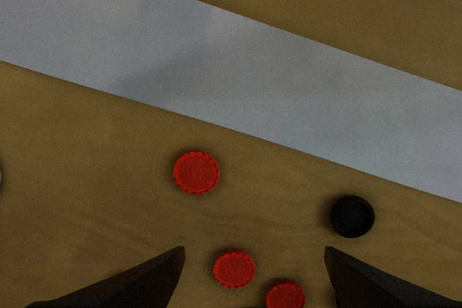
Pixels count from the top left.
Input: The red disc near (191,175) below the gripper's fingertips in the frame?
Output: No.
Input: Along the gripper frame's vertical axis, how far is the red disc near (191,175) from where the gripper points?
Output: Up: 3.9 centimetres.
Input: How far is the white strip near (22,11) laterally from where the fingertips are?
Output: Left: 14.5 centimetres.
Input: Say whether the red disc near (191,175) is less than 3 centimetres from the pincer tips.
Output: No.
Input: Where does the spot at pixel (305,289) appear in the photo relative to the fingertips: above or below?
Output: Below.
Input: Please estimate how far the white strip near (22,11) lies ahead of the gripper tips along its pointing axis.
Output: ~3.1 centimetres.
